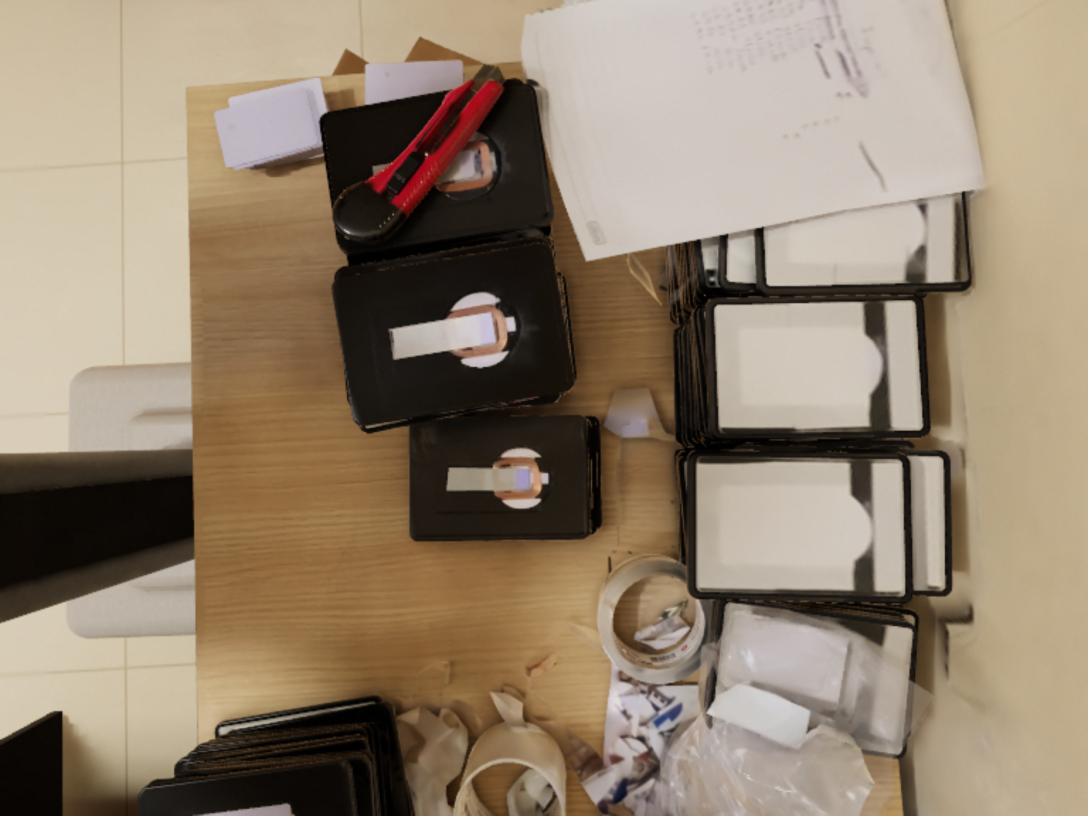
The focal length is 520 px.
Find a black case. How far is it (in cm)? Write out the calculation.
Position in the image: (529, 308)
Edge pixels: (341, 353), (563, 315)
Span in pixels = sqrt((563 - 341)**2 + (353 - 315)**2) = 225 px
Physical span ~ 15.1 cm
Distance from the camera = focal length * physical span / span in pixels = 520 * 15.1 / 225 = 34.9 cm
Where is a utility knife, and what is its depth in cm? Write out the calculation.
Position in the image: (371, 220)
Edge pixels: (345, 236), (504, 77)
Span in pixels = sqrt((504 - 345)**2 + (236 - 77)**2) = 225 px
Physical span ~ 15.3 cm
Distance from the camera = focal length * physical span / span in pixels = 520 * 15.3 / 225 = 35.4 cm
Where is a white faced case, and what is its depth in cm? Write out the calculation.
Position in the image: (741, 505)
Edge pixels: (687, 525), (912, 528)
Span in pixels = sqrt((912 - 687)**2 + (528 - 525)**2) = 225 px
Physical span ~ 15.3 cm
Distance from the camera = focal length * physical span / span in pixels = 520 * 15.3 / 225 = 35.4 cm
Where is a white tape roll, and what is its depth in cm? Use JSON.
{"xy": [524, 747], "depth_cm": 42.2}
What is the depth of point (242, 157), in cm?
46.6
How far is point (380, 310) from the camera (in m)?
0.351
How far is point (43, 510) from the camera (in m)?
0.553
